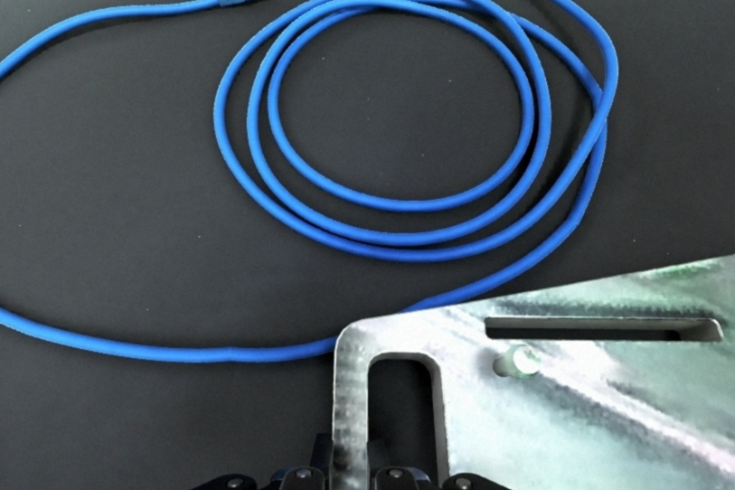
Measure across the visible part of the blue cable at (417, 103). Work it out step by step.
Real size ≈ 22.7 cm
Opposite edges: (295, 7), (574, 228)
Apparent size = √((574 - 295)² + (228 - 7)²) = 356 px
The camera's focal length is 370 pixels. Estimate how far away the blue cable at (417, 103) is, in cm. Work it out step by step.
Distance = focal length × real size / apparent size = 370 × 22.7 / 356 = 23.6 cm
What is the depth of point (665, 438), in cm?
14.2
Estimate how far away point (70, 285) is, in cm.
19.3
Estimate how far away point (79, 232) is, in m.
0.205
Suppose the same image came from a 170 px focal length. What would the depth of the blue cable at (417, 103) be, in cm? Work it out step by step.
Distance = focal length × real size / apparent size = 170 × 22.7 / 356 = 10.8 cm
